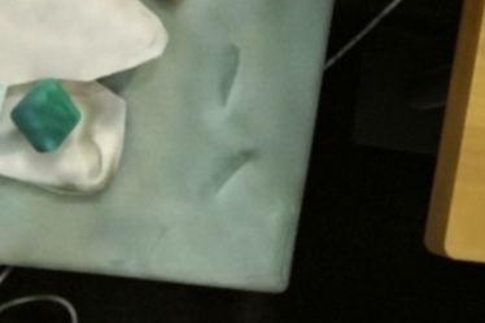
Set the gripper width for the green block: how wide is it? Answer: 61mm.
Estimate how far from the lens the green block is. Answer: 653mm.
